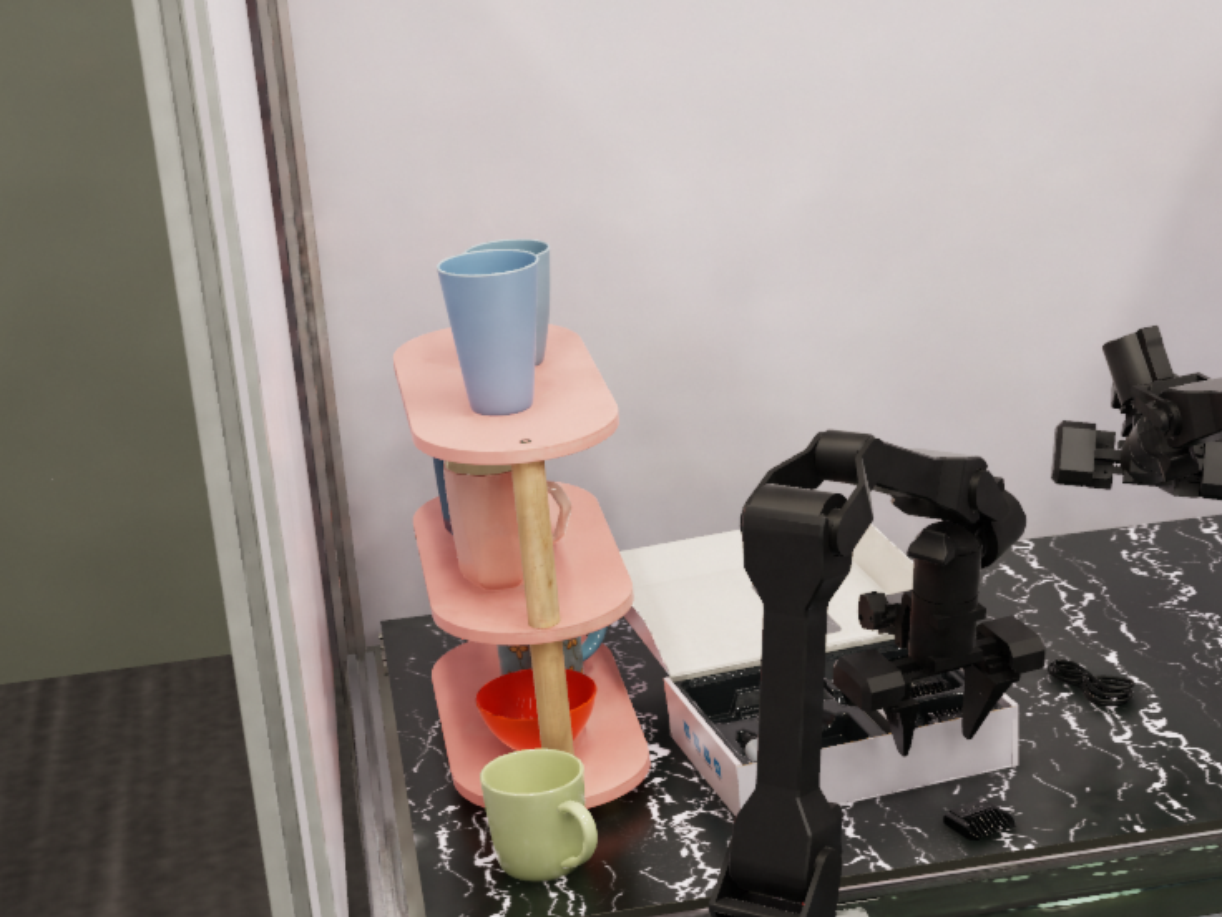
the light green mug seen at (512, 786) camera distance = 6.9 ft.
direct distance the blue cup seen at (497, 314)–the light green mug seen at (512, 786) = 1.3 ft.
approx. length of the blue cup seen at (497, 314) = 0.5 ft.
